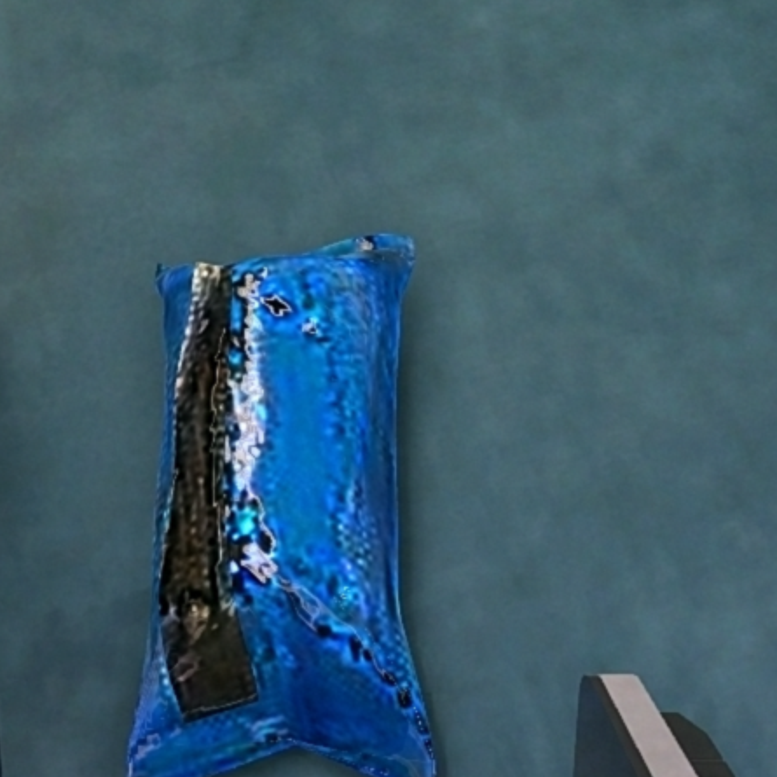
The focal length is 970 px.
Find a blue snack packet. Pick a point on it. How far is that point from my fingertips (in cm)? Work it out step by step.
Where the fingertips would meet: pixel (288, 717), depth ≈ 14.1 cm
Blue snack packet: pixel (224, 664), depth ≈ 18.3 cm
Ahead = object depth − fingertip depth = 18.3 − 14.1 = 4.2 cm
Right of the fingertips ≈ -1.4 cm
Down from the fingertips ≈ 0.2 cm
Total distance = √(ahead² + right² + down²) = √(4.2² + (-1.4)² + 0.2²) = 4.4 cm
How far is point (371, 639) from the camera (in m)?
0.181
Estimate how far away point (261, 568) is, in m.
0.178
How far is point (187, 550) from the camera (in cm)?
18.2
